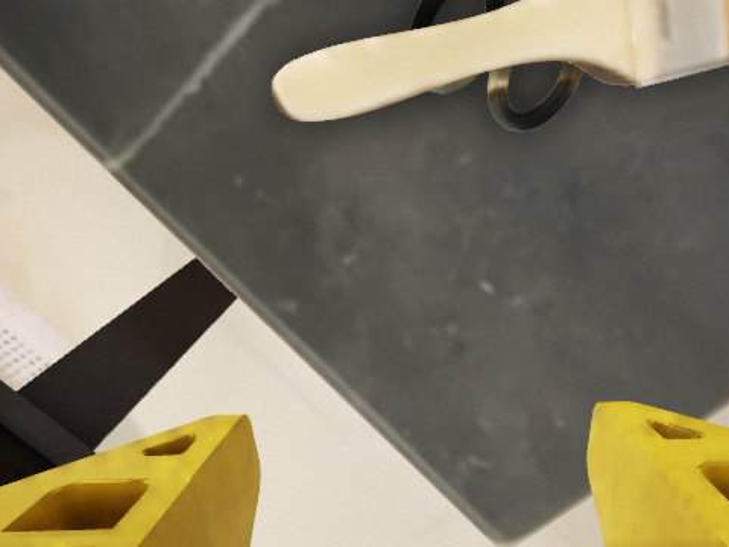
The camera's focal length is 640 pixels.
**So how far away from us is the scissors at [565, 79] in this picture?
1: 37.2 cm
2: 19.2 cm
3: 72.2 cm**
2

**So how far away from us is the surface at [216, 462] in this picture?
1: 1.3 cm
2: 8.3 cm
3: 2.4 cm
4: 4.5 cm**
2

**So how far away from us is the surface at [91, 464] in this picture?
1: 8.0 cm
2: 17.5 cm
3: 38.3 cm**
1

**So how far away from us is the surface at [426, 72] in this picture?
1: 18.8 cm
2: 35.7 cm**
1

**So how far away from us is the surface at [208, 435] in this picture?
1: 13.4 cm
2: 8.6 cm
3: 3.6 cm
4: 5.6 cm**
2

